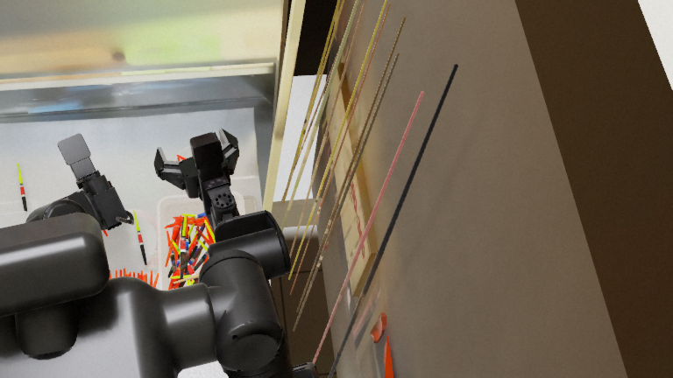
So how far away from us is the spot at pixel 109,290 in this picture?
Answer: The photo places the spot at pixel 109,290 at a depth of 40.8 in.
I'd like to know which is nearer the camera: the spot at pixel 8,324 or the spot at pixel 88,178.
Answer: Of the spot at pixel 8,324 and the spot at pixel 88,178, the lower depth value goes to the spot at pixel 8,324.
I'd like the distance from the camera to the spot at pixel 45,336.
Answer: From where the picture was taken, the spot at pixel 45,336 is about 38.4 in away.
What's the 3D distance the spot at pixel 45,336 to the spot at pixel 109,290?
Answer: The distance of the spot at pixel 45,336 from the spot at pixel 109,290 is about 3.7 in.
Which would the camera see as farther away: the spot at pixel 166,258 or the spot at pixel 194,153?
Answer: Checking the spot at pixel 166,258 against the spot at pixel 194,153, the farther from the camera turns out to be the spot at pixel 166,258.
Depth of the spot at pixel 220,262 from the viewer?
Answer: The depth of the spot at pixel 220,262 is 44.0 in.
